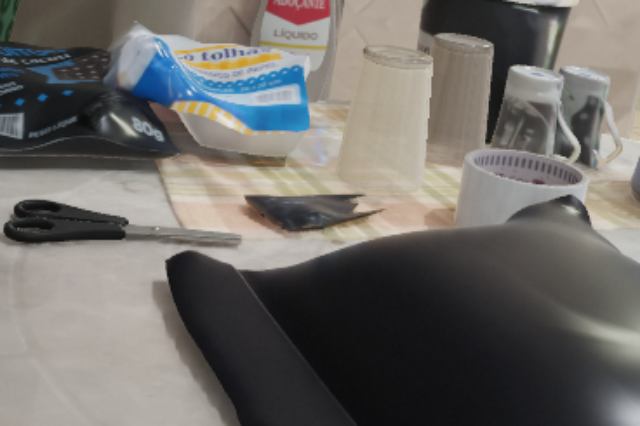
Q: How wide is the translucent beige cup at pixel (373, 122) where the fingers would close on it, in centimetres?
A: Probably around 6.1cm.
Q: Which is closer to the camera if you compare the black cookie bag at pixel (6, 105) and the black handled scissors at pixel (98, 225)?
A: The black handled scissors is in front.
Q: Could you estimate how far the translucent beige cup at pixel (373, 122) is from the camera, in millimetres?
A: The translucent beige cup at pixel (373, 122) sits about 818mm away.
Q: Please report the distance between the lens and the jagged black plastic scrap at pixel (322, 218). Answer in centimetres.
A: It's roughly 73.2cm from the lens.
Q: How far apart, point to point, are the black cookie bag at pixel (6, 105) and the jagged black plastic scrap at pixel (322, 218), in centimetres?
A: I get 24.7cm.
